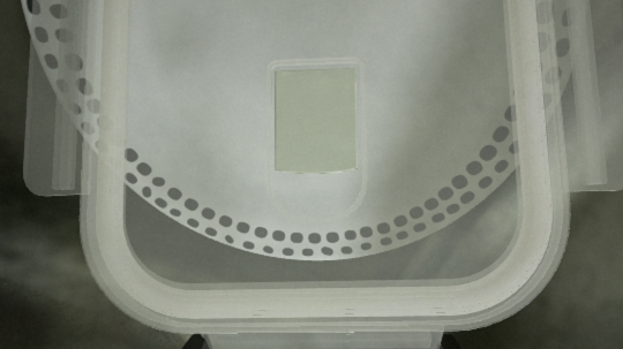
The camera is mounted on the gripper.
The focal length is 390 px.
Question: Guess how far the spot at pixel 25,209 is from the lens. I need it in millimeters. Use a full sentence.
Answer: The estimated depth of the spot at pixel 25,209 from the camera is 284 mm.

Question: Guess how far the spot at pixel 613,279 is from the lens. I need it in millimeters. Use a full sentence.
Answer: The estimated depth of the spot at pixel 613,279 from the camera is 151 mm.

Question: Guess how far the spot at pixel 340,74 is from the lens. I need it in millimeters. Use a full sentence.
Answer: The estimated depth of the spot at pixel 340,74 from the camera is 108 mm.

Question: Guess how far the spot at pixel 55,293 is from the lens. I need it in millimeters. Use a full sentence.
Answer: The estimated depth of the spot at pixel 55,293 from the camera is 278 mm.

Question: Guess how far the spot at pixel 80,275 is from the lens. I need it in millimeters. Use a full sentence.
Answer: The estimated depth of the spot at pixel 80,275 from the camera is 287 mm.

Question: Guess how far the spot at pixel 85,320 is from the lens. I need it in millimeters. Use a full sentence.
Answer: The estimated depth of the spot at pixel 85,320 from the camera is 270 mm.

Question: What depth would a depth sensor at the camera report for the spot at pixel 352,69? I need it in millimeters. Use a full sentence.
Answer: Along the camera's viewing axis, the spot at pixel 352,69 is 108 mm out.

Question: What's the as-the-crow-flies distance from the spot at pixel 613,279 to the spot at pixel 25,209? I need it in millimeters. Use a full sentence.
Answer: Measured in 3D, the distance from the spot at pixel 613,279 to the spot at pixel 25,209 is 351 mm.

